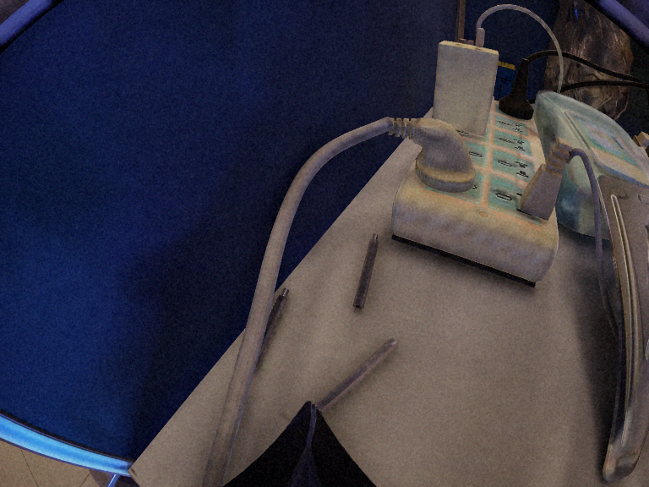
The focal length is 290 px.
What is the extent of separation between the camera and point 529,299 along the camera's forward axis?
0.132 m

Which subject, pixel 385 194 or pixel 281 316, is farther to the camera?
pixel 385 194

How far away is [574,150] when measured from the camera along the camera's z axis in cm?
10.2

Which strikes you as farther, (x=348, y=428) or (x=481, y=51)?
(x=481, y=51)

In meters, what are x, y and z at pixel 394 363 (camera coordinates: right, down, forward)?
(0.031, 0.053, 0.120)

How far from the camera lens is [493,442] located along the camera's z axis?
0.287 ft

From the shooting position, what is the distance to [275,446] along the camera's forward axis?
0.058m

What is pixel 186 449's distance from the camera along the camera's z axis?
9.5 cm

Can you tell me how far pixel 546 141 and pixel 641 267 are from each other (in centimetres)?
14.6

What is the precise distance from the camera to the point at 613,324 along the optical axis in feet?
0.322

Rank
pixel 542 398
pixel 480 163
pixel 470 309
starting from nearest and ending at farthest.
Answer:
pixel 542 398 < pixel 470 309 < pixel 480 163

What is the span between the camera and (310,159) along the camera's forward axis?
0.433ft

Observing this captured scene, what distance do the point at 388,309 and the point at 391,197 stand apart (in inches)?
3.54

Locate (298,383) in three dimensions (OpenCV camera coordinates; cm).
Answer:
(-1.1, 6.0, 11.7)

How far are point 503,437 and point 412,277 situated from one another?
93 millimetres

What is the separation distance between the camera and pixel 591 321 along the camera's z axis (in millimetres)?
114

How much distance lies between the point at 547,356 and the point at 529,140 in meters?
0.173
